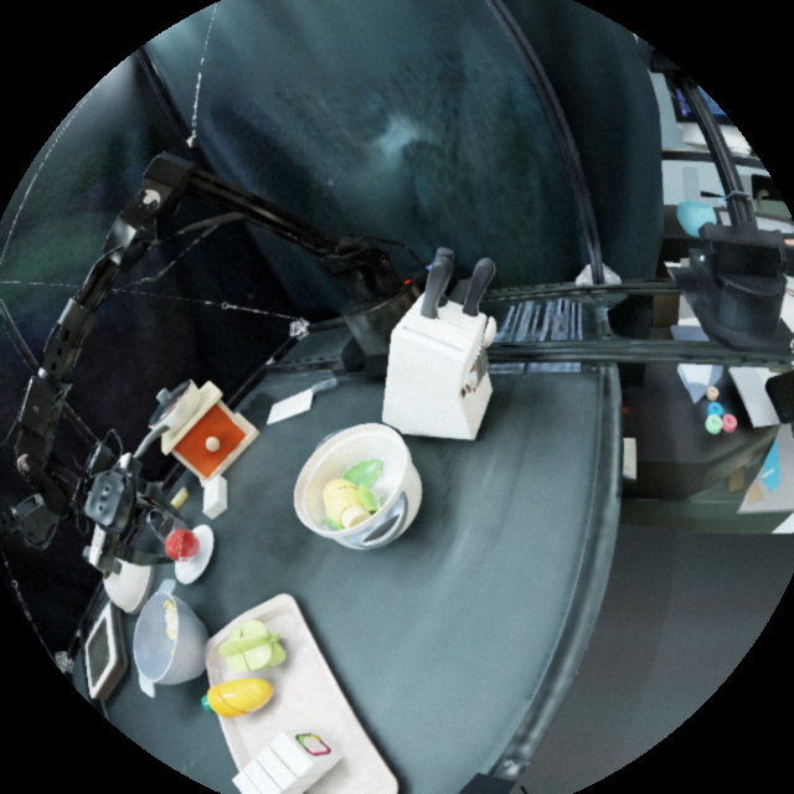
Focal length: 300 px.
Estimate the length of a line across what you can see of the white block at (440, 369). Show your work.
True span ~ 13.9 cm
Edge pixels: (433, 436), (448, 300)
Span in the image = sqrt((448 - 433)**2 + (436 - 300)**2) = 137 px
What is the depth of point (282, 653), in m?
0.18
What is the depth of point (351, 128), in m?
0.42
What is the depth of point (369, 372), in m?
0.43
